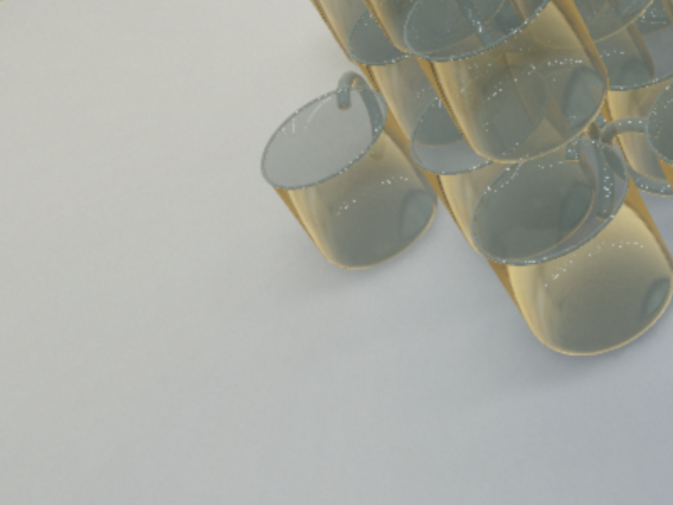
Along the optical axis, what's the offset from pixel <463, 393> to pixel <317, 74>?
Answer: Roughly 19.4 centimeters farther from the camera.
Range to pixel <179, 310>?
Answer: It's about 61.5 centimeters away.
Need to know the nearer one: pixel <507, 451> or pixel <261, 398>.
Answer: Pretty sure it's pixel <507, 451>.
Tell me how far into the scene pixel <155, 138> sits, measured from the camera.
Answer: Around 72.7 centimeters.
